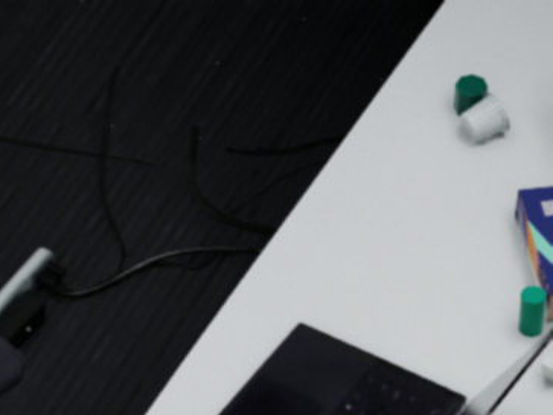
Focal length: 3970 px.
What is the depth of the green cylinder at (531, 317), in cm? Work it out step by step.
Actual span ≈ 6.3 cm
Edges: (530, 336), (534, 285)
Span in the image = √((534 − 530)² + (336 − 285)²) = 51 px
Distance = focal length × actual span / span in the image = 3970 × 6.3 / 51 = 490.4 cm
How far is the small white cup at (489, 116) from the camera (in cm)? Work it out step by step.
Actual span ≈ 5.6 cm
Edges: (466, 132), (504, 107)
Span in the image = √((504 − 466)² + (132 − 107)²) = 45 px
Distance = focal length × actual span / span in the image = 3970 × 5.6 / 45 = 494.0 cm
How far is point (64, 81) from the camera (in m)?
6.109
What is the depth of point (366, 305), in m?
4.691
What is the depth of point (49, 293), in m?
5.801
